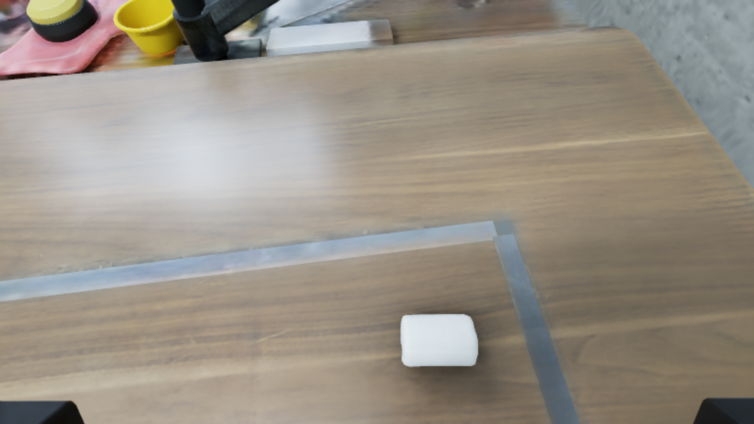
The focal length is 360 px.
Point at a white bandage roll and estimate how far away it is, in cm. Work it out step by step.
Location: (450, 343)
Edges: (400, 340), (478, 340)
Apparent size = 478 - 400 = 78 px
Real size ≈ 5.0 cm
Distance = focal length × real size / apparent size = 360 × 5.0 / 78 = 23.1 cm
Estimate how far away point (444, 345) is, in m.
0.232
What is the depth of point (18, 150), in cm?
36.6
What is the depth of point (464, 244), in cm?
30.2
